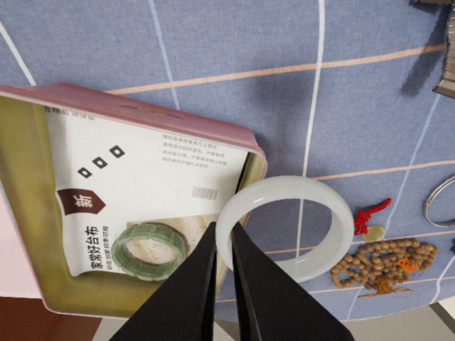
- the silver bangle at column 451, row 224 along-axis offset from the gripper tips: 5.2 cm.
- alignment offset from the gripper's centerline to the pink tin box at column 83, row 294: Left: 14.5 cm / down: 11.8 cm.
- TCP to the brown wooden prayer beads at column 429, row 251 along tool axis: 5.1 cm.
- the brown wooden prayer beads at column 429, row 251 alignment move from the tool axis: Right: 23.2 cm / down: 9.3 cm.
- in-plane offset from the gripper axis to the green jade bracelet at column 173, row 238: Left: 4.8 cm / down: 5.6 cm.
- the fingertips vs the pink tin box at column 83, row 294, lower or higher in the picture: Higher.
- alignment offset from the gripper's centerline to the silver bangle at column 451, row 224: Right: 23.5 cm / down: 5.3 cm.
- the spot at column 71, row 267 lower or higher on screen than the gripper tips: Lower.
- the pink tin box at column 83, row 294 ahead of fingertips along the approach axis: 3.2 cm.
